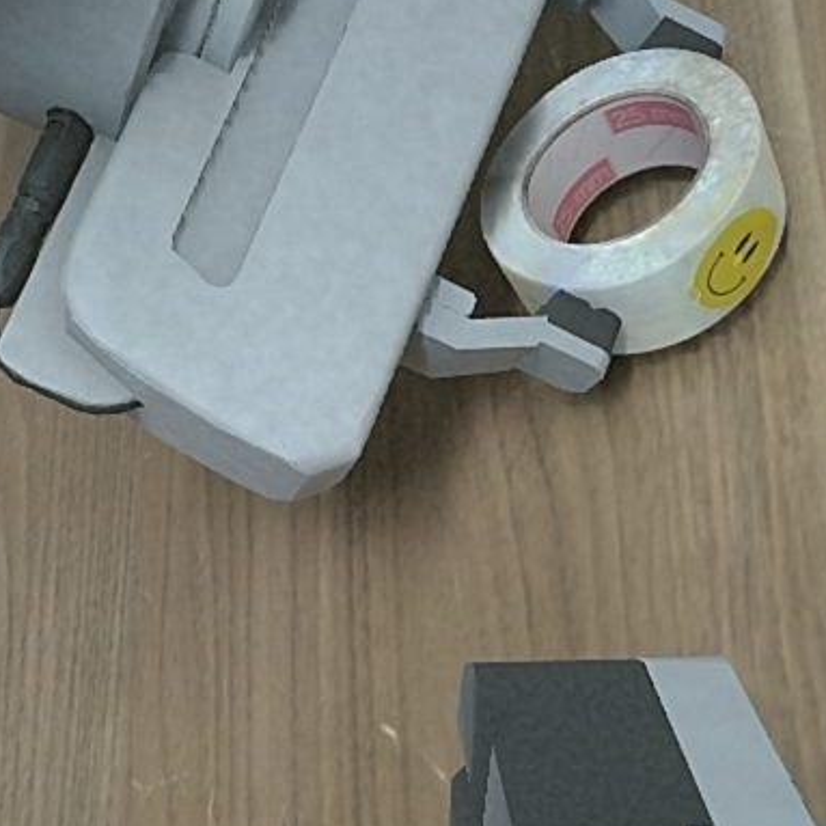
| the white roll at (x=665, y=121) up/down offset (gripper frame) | down by 2.1 cm |
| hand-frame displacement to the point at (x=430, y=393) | right by 4.9 cm; down by 9.2 cm; forward by 27.7 cm |
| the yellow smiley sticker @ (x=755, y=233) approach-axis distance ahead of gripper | 23.6 cm |
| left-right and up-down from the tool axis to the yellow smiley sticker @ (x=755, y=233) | right by 11.4 cm; down by 3.7 cm |
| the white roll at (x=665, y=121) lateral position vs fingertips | right by 10.0 cm |
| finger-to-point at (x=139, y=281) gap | 21.5 cm |
